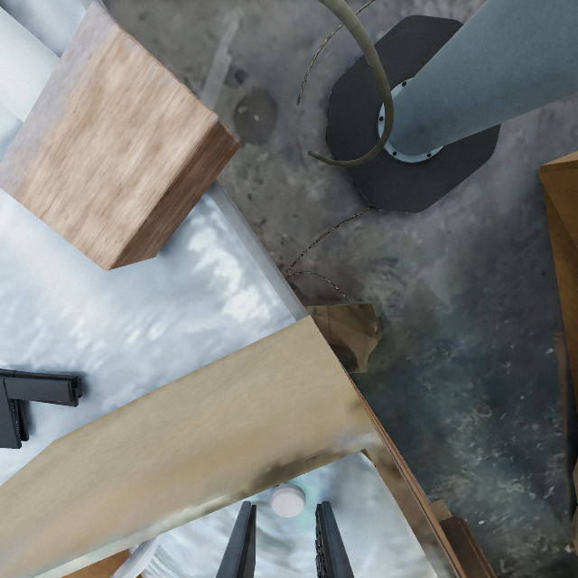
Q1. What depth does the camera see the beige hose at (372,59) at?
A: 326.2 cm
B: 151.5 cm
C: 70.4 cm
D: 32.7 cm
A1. D

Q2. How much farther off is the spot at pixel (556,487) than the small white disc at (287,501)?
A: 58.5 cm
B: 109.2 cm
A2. B

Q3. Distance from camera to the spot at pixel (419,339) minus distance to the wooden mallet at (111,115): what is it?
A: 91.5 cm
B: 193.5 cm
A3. A

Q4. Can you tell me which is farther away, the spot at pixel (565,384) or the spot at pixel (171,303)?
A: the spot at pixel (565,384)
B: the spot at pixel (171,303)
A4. A

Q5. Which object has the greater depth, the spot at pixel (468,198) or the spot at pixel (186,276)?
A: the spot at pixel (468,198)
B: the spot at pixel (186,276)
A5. A

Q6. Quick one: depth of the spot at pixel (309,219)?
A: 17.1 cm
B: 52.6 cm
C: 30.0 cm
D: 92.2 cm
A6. D

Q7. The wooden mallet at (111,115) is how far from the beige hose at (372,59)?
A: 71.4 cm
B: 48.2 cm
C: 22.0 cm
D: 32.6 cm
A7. D

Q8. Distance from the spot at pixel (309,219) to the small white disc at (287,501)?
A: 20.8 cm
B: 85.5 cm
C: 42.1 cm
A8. B

